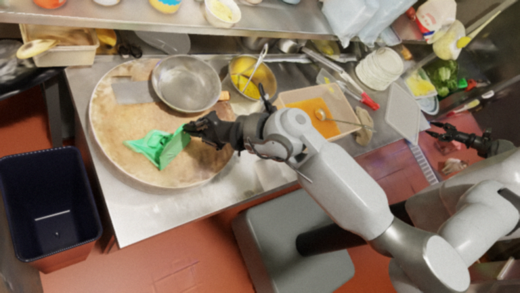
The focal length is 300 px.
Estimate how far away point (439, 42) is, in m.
1.665
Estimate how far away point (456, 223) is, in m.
0.621
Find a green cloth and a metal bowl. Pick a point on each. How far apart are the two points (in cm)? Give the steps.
Green cloth: pixel (153, 148), depth ≈ 80.6 cm
Metal bowl: pixel (193, 84), depth ≈ 93.7 cm
Offset in the image plane ≈ 21.6 cm
Depth offset = 93.7 - 80.6 = 13.1 cm
Distance = √(offset in the image plane² + depth offset²) = √(21.6² + 13.1²) = 25.3 cm
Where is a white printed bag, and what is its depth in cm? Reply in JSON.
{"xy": [437, 22], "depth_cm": 153.7}
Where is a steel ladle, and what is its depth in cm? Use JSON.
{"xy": [257, 64], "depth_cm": 112.6}
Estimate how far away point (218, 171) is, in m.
0.885
